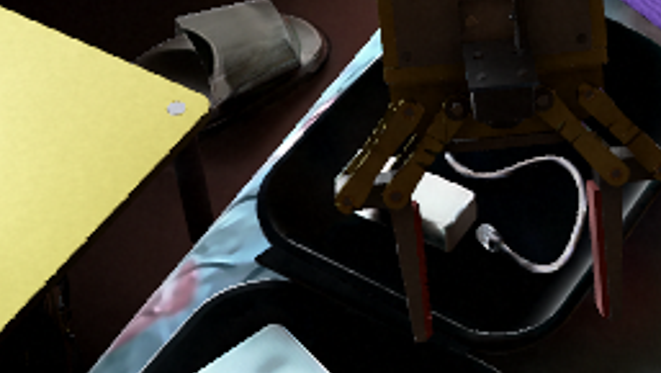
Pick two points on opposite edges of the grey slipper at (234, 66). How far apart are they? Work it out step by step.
True span: about 9.3 cm
Endpoints: (206, 10), (250, 99)
Apparent span = sqrt((250 - 206)^2 + (99 - 10)^2) = 99 px
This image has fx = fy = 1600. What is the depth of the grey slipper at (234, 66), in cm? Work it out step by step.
Depth = focal length * true span / apparent span = 1600 * 9.3 / 99 = 150.3 cm
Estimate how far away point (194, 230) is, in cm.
115.2
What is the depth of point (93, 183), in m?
1.02
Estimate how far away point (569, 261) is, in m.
0.86
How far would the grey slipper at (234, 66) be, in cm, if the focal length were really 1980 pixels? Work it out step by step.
Depth = focal length * true span / apparent span = 1980 * 9.3 / 99 = 186.0 cm
